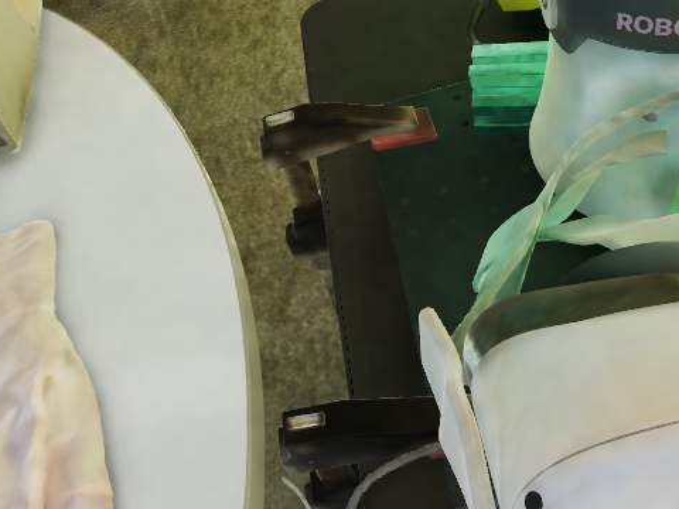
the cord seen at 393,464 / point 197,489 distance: 13.8 cm
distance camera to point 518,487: 20.8 cm
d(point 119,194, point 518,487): 50.5 cm
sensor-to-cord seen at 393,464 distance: 41.0 cm
